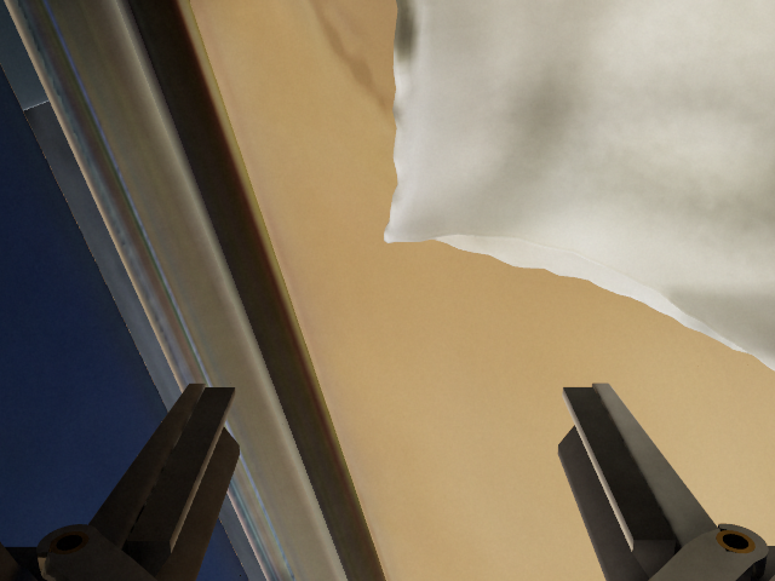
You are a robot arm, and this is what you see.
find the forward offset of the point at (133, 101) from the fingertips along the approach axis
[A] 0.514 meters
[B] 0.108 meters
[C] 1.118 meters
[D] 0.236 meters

[D]

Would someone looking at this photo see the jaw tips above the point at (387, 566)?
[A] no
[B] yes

[B]

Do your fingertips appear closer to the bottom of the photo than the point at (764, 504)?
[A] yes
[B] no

[B]

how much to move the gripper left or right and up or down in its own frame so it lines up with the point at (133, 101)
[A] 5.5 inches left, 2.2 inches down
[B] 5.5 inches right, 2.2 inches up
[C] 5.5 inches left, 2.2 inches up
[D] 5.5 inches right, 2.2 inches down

[C]

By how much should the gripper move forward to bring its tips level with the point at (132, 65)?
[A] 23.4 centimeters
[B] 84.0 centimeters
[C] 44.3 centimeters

[A]

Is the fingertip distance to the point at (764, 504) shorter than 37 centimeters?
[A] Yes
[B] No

[A]

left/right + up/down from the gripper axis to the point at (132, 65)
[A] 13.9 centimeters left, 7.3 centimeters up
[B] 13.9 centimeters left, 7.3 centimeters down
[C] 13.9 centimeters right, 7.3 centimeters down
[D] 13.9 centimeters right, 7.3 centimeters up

[A]

